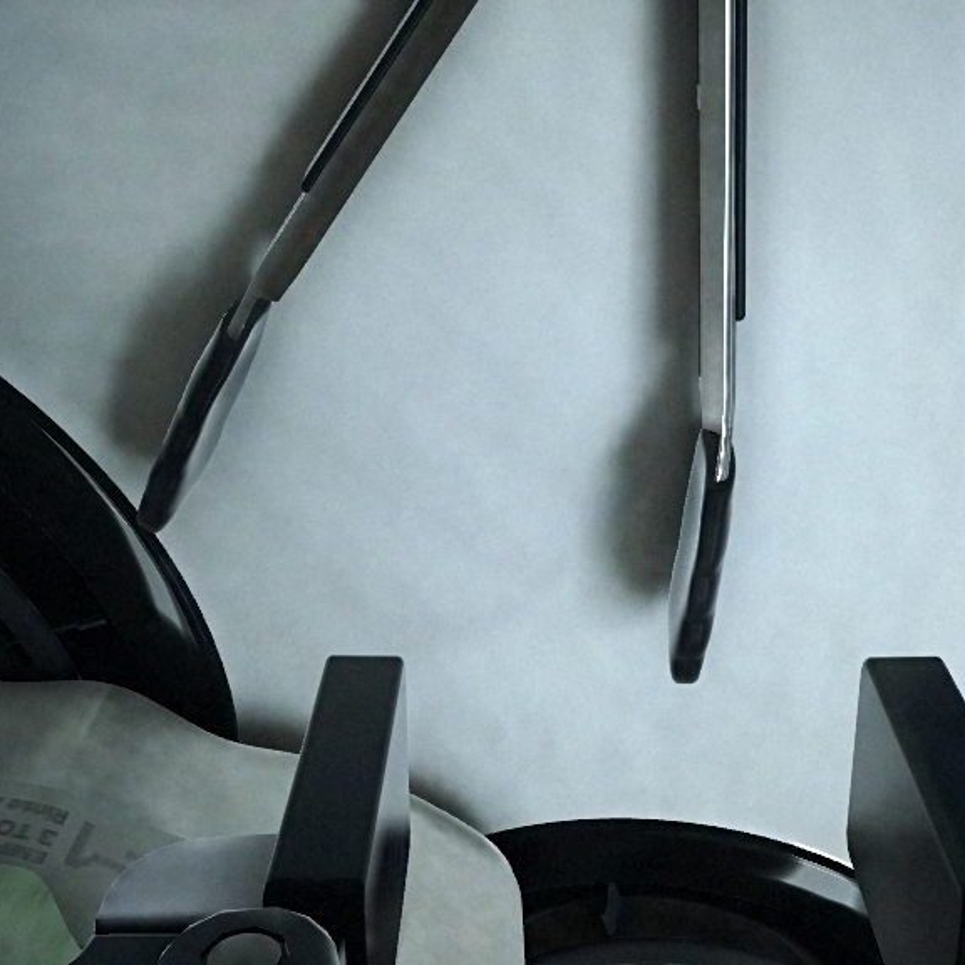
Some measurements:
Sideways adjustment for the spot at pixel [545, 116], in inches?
Approximately 0.3 in left.

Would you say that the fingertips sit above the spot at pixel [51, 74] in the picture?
No.

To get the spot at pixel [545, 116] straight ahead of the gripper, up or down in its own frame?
Move the gripper up.

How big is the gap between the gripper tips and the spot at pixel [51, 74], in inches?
Something like 7.3 in.

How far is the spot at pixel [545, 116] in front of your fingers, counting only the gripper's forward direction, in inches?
5.6 in from the fingertips.

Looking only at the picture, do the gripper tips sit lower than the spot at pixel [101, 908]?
No.

